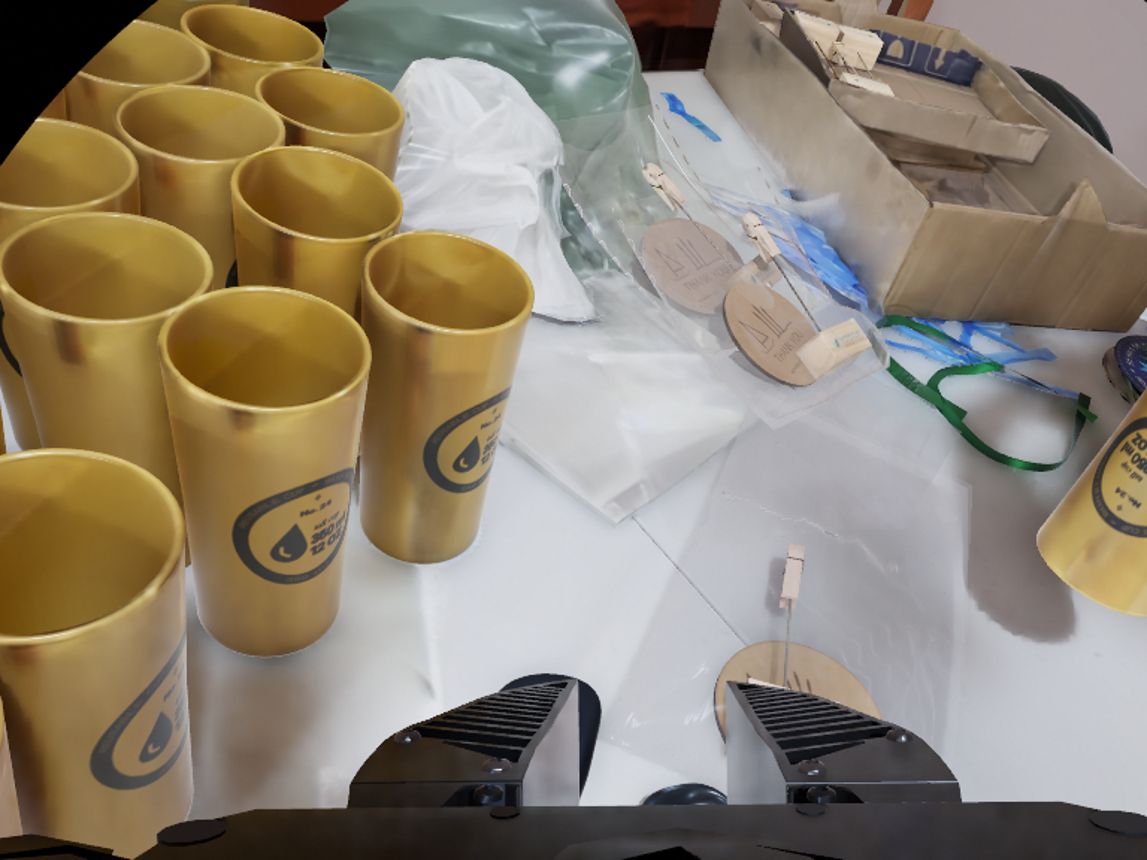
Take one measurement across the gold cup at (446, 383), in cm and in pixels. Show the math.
Physical size ≈ 14.6 cm
Opposite edges: (444, 561), (448, 231)
Size in pixels = √((448 − 444)² + (561 − 231)²) = 330 px
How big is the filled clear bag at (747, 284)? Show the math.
Physical size ≈ 17.0 cm
Opposite edges: (677, 189), (831, 399)
Size in pixels = √((831 − 677)² + (399 − 189)²) = 260 px
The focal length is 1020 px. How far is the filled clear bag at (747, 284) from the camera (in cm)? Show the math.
Distance = focal length × physical size / size in pixels = 1020 × 17.0 / 260 = 66.7 cm
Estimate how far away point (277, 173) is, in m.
0.42
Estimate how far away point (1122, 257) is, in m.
0.78
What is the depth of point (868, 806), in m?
0.08
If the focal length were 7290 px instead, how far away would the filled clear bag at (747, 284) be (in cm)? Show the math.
Distance = focal length × physical size / size in pixels = 7290 × 17.0 / 260 = 476.7 cm
